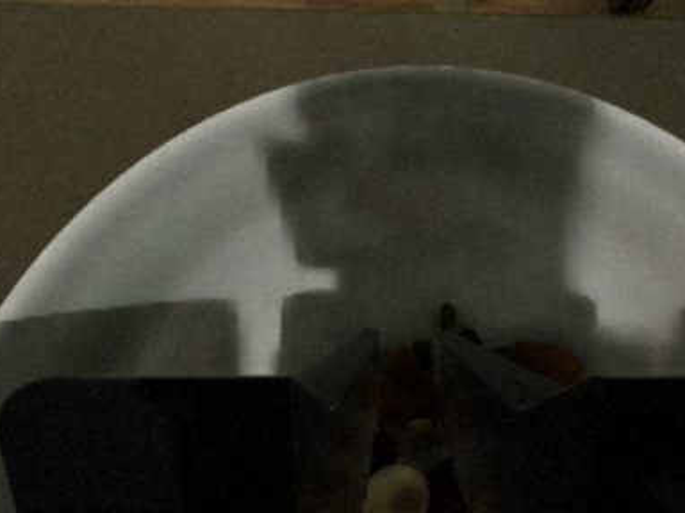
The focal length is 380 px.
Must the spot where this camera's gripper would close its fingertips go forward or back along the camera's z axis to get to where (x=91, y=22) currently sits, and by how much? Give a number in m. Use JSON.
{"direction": "forward", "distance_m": 0.090}

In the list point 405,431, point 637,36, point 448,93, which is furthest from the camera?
point 637,36

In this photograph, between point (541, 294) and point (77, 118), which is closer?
point (541, 294)

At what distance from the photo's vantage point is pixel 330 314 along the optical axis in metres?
0.119

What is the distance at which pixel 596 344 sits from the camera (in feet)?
0.337

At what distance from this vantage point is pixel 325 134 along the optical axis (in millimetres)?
91

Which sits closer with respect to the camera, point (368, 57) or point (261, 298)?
point (261, 298)

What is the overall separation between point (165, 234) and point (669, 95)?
0.206m

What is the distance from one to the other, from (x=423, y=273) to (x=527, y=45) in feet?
0.431

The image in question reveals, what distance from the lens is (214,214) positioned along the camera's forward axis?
94mm

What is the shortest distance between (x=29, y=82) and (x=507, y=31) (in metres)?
0.220

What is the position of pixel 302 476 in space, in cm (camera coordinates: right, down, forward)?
(-0.4, 2.4, 4.2)

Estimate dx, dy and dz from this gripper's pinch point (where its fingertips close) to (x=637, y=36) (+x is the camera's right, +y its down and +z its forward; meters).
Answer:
(0.121, -0.130, 0.056)

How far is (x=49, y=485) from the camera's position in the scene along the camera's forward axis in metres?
0.042

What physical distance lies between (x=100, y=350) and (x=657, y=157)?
4.86 inches

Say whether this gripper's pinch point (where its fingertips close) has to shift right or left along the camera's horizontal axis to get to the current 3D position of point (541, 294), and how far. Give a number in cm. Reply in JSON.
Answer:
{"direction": "right", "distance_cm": 4.1}

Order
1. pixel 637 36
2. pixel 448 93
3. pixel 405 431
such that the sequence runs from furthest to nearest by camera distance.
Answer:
pixel 637 36, pixel 405 431, pixel 448 93

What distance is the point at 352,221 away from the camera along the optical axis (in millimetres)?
111

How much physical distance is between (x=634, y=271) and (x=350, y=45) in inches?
6.04

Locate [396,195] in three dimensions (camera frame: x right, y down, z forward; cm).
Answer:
(1.6, -1.7, 10.7)

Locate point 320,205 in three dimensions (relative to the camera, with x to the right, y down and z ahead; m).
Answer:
(-0.006, -0.014, 0.105)

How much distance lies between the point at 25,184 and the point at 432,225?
0.549ft

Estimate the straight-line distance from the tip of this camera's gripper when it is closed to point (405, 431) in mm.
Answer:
24

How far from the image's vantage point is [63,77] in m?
0.189

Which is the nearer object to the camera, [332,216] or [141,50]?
[332,216]

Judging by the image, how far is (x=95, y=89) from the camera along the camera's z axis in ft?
0.608

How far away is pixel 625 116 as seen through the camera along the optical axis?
7.2cm
